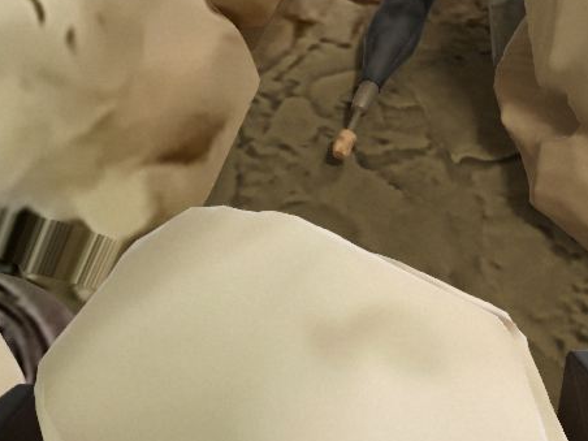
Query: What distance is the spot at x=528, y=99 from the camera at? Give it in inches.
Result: 12.8
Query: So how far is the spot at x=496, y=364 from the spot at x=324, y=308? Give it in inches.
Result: 0.7
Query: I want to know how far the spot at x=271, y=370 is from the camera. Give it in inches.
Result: 2.8
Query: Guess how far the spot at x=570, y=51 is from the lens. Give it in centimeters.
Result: 27.9
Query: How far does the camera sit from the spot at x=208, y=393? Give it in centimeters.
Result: 7.1
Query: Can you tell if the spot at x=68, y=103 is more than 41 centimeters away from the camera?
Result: No.
